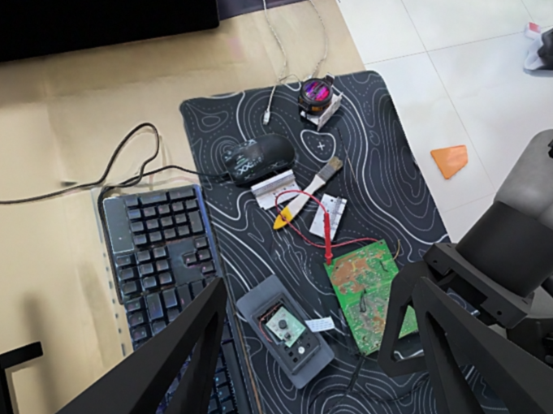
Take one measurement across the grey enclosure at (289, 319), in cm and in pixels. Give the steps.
Real size ≈ 15.1 cm
Opposite edges: (261, 281), (324, 367)
Apparent size = sqrt((324 - 261)^2 + (367 - 281)^2) = 107 px
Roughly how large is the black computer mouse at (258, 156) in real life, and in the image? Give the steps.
Real size ≈ 12.0 cm
Opposite edges: (227, 169), (291, 143)
Apparent size = sqrt((291 - 227)^2 + (169 - 143)^2) = 69 px
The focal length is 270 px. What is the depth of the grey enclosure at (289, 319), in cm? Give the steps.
Depth = focal length * real size / apparent size = 270 * 15.1 / 107 = 38.1 cm
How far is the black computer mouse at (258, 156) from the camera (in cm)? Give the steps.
Depth = focal length * real size / apparent size = 270 * 12.0 / 69 = 47.0 cm
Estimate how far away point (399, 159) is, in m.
0.53
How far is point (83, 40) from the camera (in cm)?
44.4
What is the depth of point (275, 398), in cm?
40.6
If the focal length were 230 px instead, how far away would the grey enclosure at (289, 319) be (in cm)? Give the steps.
Depth = focal length * real size / apparent size = 230 * 15.1 / 107 = 32.5 cm
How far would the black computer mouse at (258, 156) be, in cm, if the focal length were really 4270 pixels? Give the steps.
Depth = focal length * real size / apparent size = 4270 * 12.0 / 69 = 742.6 cm
